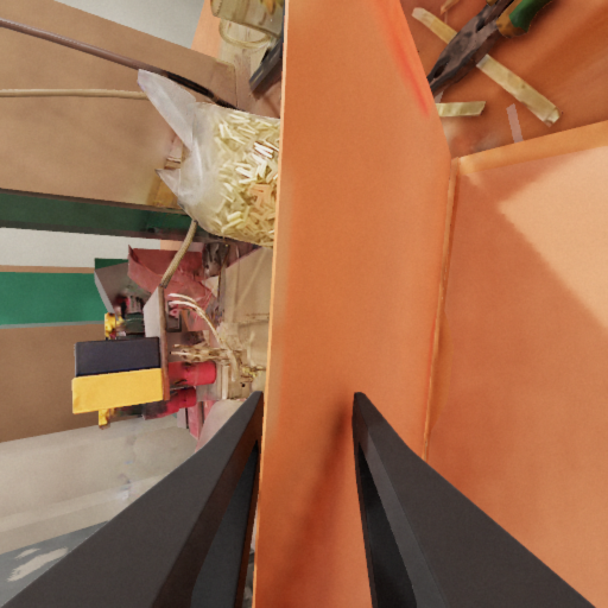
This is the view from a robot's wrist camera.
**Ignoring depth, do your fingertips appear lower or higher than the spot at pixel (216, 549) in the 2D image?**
Higher.

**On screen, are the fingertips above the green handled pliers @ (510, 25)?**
No.

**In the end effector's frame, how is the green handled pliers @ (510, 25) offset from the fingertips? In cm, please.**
Right 12.9 cm, up 13.9 cm, forward 20.3 cm.

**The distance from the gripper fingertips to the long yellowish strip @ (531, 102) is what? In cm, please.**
25.2 cm.

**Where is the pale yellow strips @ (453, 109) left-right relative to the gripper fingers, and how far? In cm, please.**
Right 11.3 cm.

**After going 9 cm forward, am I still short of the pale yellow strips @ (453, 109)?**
Yes.

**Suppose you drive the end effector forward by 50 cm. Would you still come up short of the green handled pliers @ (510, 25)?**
No.

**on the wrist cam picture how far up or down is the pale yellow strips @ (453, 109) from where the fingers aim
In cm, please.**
Up 9.2 cm.

